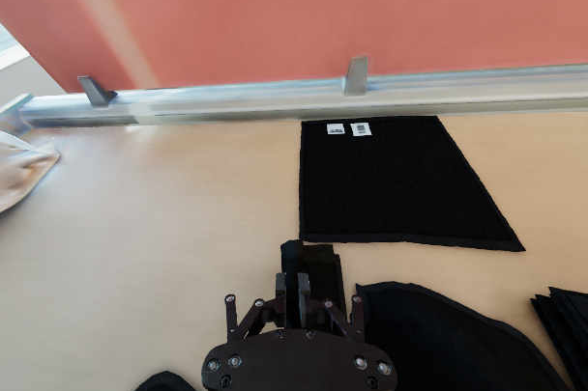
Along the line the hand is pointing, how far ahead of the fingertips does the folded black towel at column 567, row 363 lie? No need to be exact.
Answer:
0.02 m.
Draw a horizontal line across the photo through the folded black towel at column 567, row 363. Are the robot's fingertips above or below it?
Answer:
In the photo, the robot's fingertips are above the folded black towel at column 567, row 363.
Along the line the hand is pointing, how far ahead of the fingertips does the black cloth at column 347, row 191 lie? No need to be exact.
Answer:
0.21 m.
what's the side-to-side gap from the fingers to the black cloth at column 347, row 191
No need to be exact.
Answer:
0.11 m to the right, approximately.
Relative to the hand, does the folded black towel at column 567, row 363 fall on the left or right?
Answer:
Right, judging by the image.
